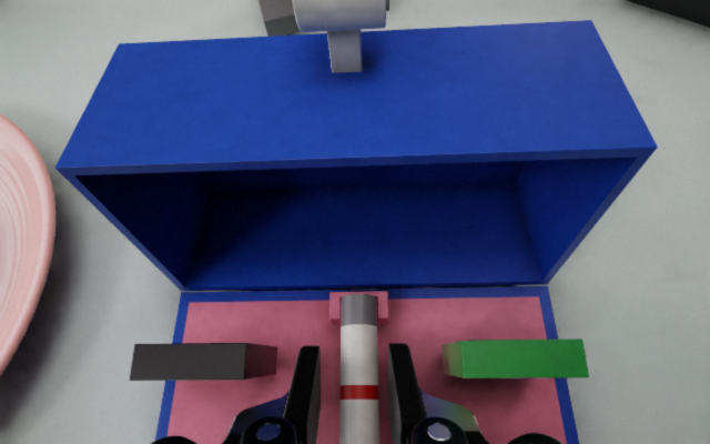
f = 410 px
[INFO] the fuse at column 354, row 407 distance to camera: 12 cm
[INFO] viewer distance to the black rectangular block at column 160, row 366: 11 cm
[INFO] true distance the green block at column 501, row 351 to pixel column 104, row 366: 15 cm
[INFO] pixel column 367, row 421 depth from viewpoint: 12 cm
[INFO] real distance pixel column 367, row 421 to the black rectangular block at column 160, row 366: 6 cm
[INFO] pixel column 104, row 366 rearward offset from the green block at column 501, row 351: 6 cm
[INFO] farther from viewpoint pixel column 158, row 16 vs pixel column 376, row 157: pixel column 158, row 16
[INFO] viewer distance to pixel column 457, row 293: 15 cm
